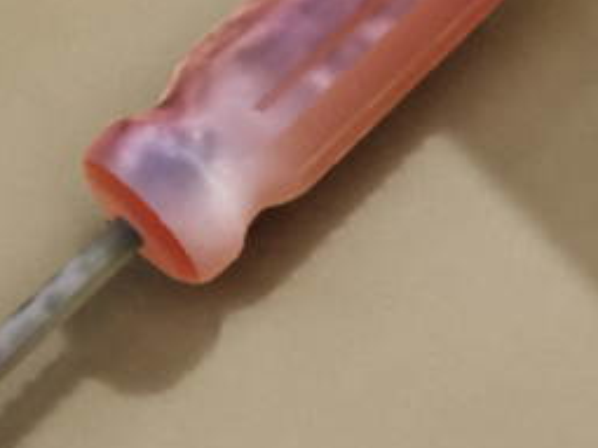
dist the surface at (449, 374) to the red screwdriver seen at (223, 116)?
0.053 meters
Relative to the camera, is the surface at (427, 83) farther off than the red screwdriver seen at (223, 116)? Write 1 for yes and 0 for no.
1
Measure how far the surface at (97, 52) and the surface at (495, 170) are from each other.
0.074 meters
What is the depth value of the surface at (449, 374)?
0.164 meters
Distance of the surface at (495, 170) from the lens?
0.178 meters
